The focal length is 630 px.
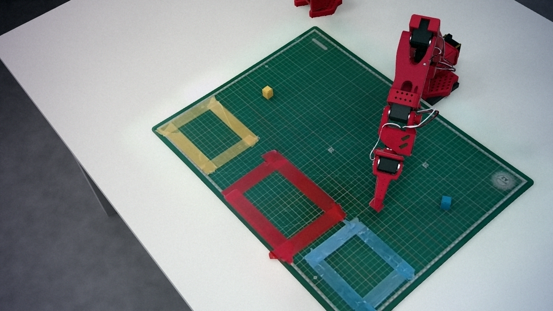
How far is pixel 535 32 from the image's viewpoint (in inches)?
54.42

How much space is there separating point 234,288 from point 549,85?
762mm

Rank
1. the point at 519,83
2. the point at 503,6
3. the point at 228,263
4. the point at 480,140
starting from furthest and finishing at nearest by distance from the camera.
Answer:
the point at 503,6 > the point at 519,83 > the point at 480,140 > the point at 228,263

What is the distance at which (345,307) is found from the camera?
3.367 feet

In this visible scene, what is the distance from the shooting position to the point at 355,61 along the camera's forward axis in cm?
136.8

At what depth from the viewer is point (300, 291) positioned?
1.05 m

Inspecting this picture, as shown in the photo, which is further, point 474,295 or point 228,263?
point 228,263

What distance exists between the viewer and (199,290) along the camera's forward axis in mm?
1069

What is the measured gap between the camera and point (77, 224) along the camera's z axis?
206.8 cm

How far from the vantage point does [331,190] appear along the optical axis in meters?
1.17

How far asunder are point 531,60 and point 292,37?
20.48 inches

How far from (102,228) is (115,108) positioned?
2.674ft

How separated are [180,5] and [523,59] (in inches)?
31.63

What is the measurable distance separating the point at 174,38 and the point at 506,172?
0.79 metres

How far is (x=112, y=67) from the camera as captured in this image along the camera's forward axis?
4.667ft

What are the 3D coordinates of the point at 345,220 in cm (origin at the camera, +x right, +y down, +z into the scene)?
(12.4, 11.7, 112.5)

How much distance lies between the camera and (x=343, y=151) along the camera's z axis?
1221mm

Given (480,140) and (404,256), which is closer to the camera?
(404,256)

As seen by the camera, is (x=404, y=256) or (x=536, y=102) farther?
(x=536, y=102)

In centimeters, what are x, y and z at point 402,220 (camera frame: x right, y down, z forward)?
(22.3, 11.6, 111.7)

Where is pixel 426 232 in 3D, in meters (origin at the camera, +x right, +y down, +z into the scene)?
(0.263, 0.135, 1.098)

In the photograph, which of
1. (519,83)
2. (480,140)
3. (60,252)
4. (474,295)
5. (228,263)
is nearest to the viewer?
(474,295)

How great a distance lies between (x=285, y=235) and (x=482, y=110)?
18.98 inches
